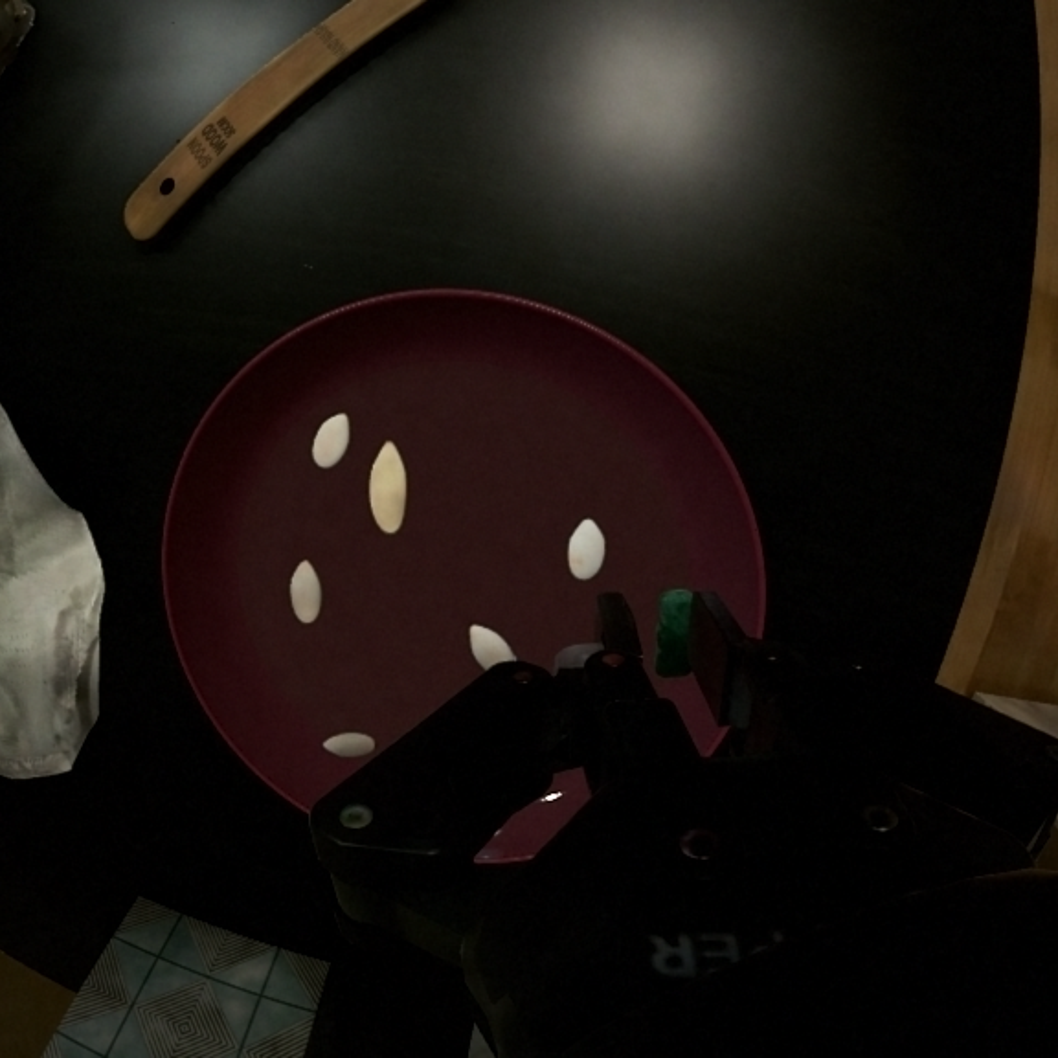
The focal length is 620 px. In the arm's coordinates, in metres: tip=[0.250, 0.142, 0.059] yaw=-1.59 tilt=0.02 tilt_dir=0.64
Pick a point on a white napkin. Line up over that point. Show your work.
White napkin: pixel (19, 693)
Going straight down, the gripper lands at: (644, 598)
Error right in the image ≈ -0.266 m
Error up in the image ≈ -0.055 m
Image right, in the arm's axes = (cos(yaw), sin(yaw)) = (cos(-1.59), sin(-1.59)) = (-0.019, -1.000)
Image up, in the arm's axes = (-sin(yaw), cos(yaw)) = (1.000, -0.019)
Move = error right * image right + error up * image up = -0.266 * (-0.019, -1.000) + (-0.055) * (1.000, -0.019) = (-0.050, 0.267) m
Goal = tip + move = (0.250, 0.142) + (-0.050, 0.267) = (0.200, 0.409) m
Distance to move = sqrt((-0.050)^2 + 0.267^2) = 0.272 m
Lined up before the move (within 0.02 m)? 0.272 >= 0.02, so no
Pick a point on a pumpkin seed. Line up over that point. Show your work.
Pumpkin seed: pixel (585, 562)
Going straight down, the gripper lands at: (644, 598)
Error right in the image ≈ -0.020 m
Error up in the image ≈ 0.014 m
Image right, in the arm's axes = (cos(yaw), sin(yaw)) = (cos(-1.59), sin(-1.59)) = (-0.019, -1.000)
Image up, in the arm's axes = (-sin(yaw), cos(yaw)) = (1.000, -0.019)
Move = error right * image right + error up * image up = -0.020 * (-0.019, -1.000) + 0.014 * (1.000, -0.019) = (0.014, 0.020) m
Goal = tip + move = (0.250, 0.142) + (0.014, 0.020) = (0.264, 0.162) m
Distance to move = sqrt(0.014^2 + 0.020^2) = 0.024 m
Lined up before the move (within 0.02 m)? 0.024 >= 0.02, so no
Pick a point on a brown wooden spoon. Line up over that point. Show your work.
Brown wooden spoon: pixel (320, 48)
Going straight down, the gripper lands at: (644, 598)
Error right in the image ≈ -0.105 m
Error up in the image ≈ 0.174 m
Image right, in the arm's axes = (cos(yaw), sin(yaw)) = (cos(-1.59), sin(-1.59)) = (-0.019, -1.000)
Image up, in the arm's axes = (-sin(yaw), cos(yaw)) = (1.000, -0.019)
Move = error right * image right + error up * image up = -0.105 * (-0.019, -1.000) + 0.174 * (1.000, -0.019) = (0.176, 0.102) m
Goal = tip + move = (0.250, 0.142) + (0.176, 0.102) = (0.426, 0.244) m
Distance to move = sqrt(0.176^2 + 0.102^2) = 0.203 m
Lined up before the move (within 0.02 m)? 0.203 >= 0.02, so no
